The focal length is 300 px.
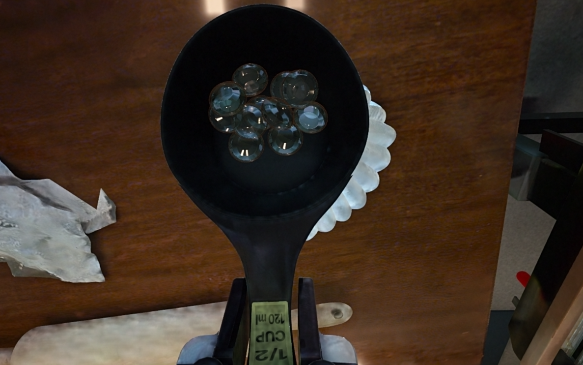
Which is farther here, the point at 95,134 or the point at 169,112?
the point at 95,134

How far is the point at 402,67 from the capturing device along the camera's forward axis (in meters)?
0.24

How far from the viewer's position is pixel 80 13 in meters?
0.22

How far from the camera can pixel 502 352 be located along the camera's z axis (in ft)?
5.02

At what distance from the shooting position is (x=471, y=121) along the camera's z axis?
255mm

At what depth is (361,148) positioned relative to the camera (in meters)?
0.12

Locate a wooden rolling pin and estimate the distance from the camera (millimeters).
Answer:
(155, 335), 307 millimeters

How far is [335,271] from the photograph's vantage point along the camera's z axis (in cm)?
32.8

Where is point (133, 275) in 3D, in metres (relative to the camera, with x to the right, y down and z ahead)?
(-0.173, 0.102, 0.332)

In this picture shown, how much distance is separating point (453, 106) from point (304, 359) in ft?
0.77

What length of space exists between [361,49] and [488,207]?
19.7cm

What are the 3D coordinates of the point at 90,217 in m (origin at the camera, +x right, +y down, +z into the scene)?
(-0.198, 0.034, 0.300)

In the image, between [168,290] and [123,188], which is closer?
[123,188]

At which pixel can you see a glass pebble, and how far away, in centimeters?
(227,94), 13.7 centimeters

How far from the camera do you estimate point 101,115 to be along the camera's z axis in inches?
10.08

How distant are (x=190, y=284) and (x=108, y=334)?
93 millimetres

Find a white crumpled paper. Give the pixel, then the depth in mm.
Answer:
(52,219), 268 mm

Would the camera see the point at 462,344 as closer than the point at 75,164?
No

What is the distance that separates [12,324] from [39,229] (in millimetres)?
197

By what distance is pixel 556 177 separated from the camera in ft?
1.48
